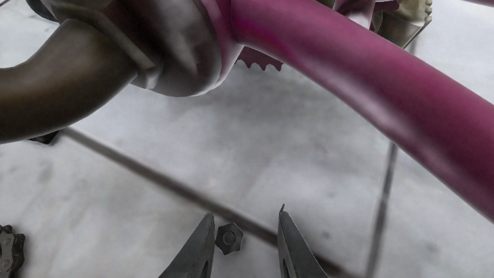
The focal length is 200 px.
In the end effector's frame, what is the left/right and up/down move toward the spot at pixel (273, 89) in cm? Roughly is fine. Answer in JSON. Use signs: + is right and down.
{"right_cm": 2, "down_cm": -4}

Left or right of the gripper: the spot at pixel (221, 84)? Answer in JSON.
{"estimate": "left"}

In the end effector's frame, what is the left/right and up/down move toward the spot at pixel (155, 110) in cm? Roughly is fine. Answer in JSON. Use signs: + is right and down.
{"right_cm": -7, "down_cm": -3}

Does the robot need to move its hand up or down, as its camera sees things, to point at the spot at pixel (221, 84)? Answer in JSON.
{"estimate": "up"}

If the gripper moves 5 cm in the direction it points, is it still short of the spot at pixel (273, 89), or not? Answer in JSON.
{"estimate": true}

What distance separates the spot at pixel (155, 110) from the camera in cm? Roughly is fine. Answer in JSON.
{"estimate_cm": 15}

